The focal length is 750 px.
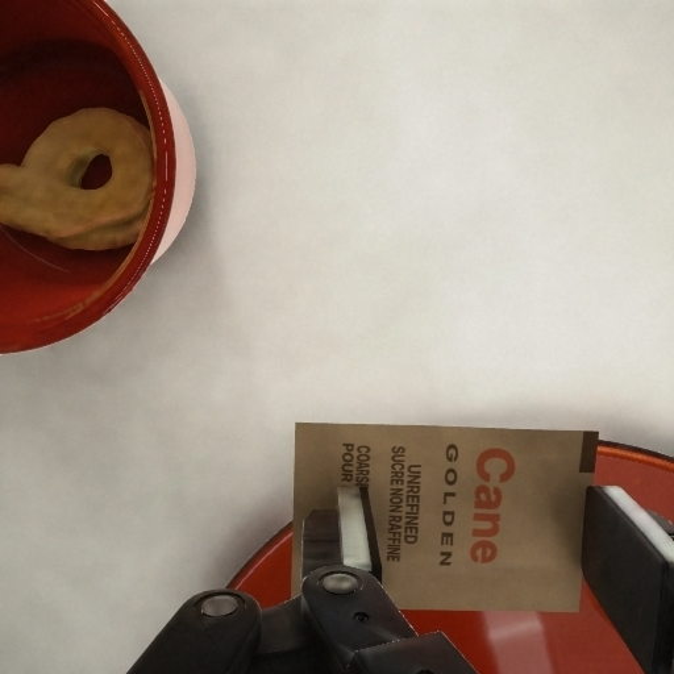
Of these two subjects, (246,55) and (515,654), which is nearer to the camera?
(246,55)

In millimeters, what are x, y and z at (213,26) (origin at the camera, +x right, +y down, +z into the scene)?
(-39, -99, 239)

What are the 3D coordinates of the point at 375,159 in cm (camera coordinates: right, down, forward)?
(1.3, -5.9, 24.8)

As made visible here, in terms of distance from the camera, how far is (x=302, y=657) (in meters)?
0.109

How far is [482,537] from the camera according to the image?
6.35 inches

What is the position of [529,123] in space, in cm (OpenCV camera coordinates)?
(6.3, -7.0, 24.7)

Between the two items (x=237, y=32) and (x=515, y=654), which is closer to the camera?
(x=237, y=32)

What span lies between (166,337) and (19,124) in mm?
83

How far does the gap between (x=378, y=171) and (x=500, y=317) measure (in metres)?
0.065

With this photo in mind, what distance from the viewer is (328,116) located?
0.803 ft

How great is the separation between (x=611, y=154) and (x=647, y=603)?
0.163 meters

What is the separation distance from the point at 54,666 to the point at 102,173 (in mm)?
184

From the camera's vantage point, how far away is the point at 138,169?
230 millimetres

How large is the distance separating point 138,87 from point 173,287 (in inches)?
3.72

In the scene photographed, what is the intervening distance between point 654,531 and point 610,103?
15.9 cm

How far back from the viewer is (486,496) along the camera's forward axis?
0.159m

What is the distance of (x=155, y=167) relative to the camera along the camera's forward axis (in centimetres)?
17.3

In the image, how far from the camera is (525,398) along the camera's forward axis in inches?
10.45

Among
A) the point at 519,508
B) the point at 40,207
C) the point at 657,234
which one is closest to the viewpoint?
the point at 519,508

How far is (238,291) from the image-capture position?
10.06 inches

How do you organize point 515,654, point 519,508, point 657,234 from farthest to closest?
point 515,654, point 657,234, point 519,508

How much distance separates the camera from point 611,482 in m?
0.251

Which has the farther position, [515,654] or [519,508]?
[515,654]
